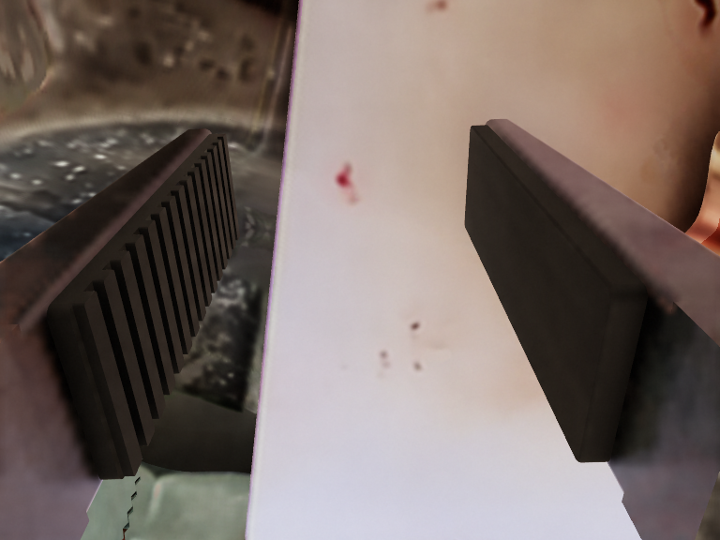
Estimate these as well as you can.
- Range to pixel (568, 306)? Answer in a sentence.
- The camera is 2.2 in from pixel (568, 306).
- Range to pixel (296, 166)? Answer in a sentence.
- The camera is 6.5 in from pixel (296, 166).
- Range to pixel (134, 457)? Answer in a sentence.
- The camera is 2.2 in from pixel (134, 457).
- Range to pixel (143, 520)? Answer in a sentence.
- The camera is 9.2 in from pixel (143, 520).
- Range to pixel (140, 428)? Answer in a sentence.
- The camera is 2.3 in from pixel (140, 428).
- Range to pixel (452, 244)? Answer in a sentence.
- The camera is 6.8 in from pixel (452, 244).
